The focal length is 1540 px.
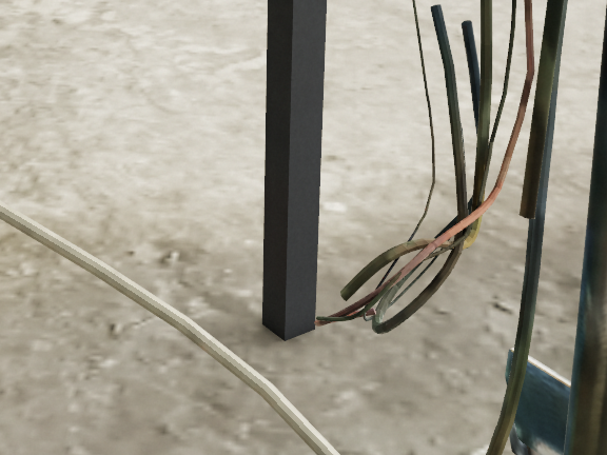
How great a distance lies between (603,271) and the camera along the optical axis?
0.923 metres

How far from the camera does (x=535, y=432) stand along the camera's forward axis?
1.398m

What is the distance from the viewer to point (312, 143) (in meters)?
1.591

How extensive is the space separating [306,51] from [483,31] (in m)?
0.697

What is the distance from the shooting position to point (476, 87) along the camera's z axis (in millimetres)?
880

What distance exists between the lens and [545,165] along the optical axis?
896 millimetres

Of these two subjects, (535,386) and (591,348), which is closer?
(591,348)

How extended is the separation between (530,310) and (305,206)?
0.711 meters

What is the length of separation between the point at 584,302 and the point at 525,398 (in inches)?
18.45

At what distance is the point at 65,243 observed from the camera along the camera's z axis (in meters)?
0.570

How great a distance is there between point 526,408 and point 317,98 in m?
0.389

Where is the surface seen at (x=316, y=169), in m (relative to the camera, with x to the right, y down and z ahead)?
(0.014, -0.061, 1.610)

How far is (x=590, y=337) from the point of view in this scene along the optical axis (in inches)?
37.24

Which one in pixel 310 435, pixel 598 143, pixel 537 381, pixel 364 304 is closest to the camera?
pixel 310 435

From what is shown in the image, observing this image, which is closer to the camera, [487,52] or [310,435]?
[310,435]

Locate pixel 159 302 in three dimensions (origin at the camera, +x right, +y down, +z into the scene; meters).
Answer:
(-0.053, 0.028, 0.564)

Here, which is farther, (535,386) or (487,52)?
(535,386)

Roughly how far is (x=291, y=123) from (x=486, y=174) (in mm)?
714

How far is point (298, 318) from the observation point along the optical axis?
168.8cm

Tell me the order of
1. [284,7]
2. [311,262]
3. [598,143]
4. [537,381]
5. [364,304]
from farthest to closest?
[311,262] → [284,7] → [537,381] → [598,143] → [364,304]

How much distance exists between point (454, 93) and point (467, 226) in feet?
0.244

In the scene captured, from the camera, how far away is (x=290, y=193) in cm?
160.1

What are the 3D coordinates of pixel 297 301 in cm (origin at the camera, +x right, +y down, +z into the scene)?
(-0.6, 8.1, 167.5)
